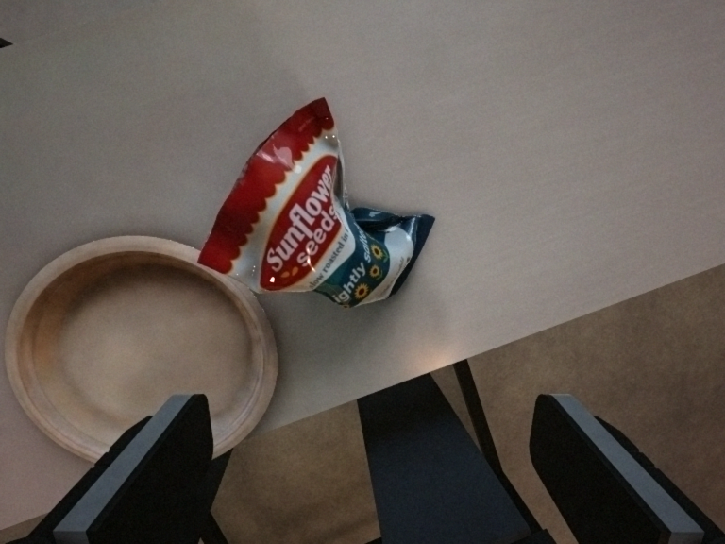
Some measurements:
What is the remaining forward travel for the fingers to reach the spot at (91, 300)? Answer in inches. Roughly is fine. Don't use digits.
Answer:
eight inches
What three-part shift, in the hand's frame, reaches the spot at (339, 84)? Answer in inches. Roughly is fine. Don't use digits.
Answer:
one inch to the left, then six inches up, then ten inches forward
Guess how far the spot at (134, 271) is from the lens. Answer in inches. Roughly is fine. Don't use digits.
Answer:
twelve inches
